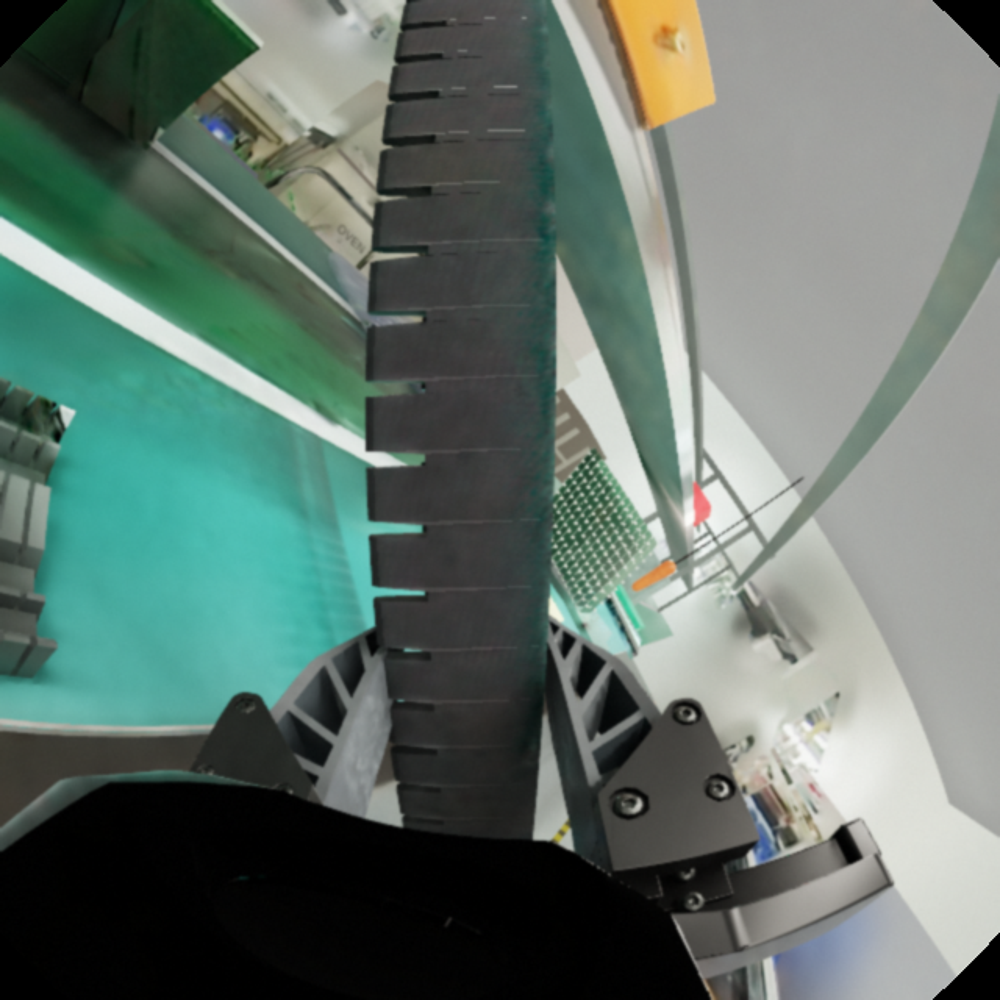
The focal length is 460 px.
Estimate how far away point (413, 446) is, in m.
0.093
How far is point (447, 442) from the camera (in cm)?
9.3
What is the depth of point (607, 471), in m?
1.165
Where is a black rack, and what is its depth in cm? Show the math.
Pixel: (486, 303)
Endpoints: (365, 419), (555, 419)
Span in the image = 555 - 365 = 190 px
Physical span ~ 4.0 cm
Distance from the camera = focal length * physical span / span in the image = 460 * 4.0 / 190 = 9.7 cm
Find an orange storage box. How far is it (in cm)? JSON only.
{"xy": [680, 78], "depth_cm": 28.6}
